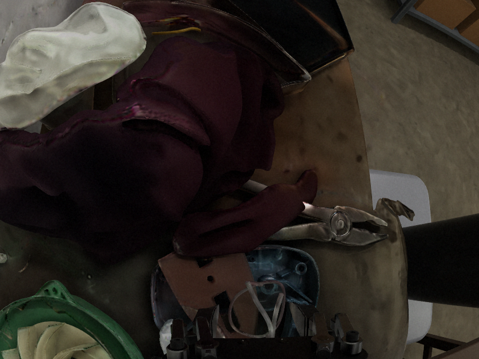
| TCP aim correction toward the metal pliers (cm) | 7.4 to the right and 6.1 up |
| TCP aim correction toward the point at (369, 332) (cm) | 14.2 to the right and 6.3 down |
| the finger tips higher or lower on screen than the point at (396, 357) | higher |
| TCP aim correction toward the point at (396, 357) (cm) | 20.8 to the right and 12.2 down |
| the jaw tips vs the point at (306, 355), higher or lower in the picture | higher |
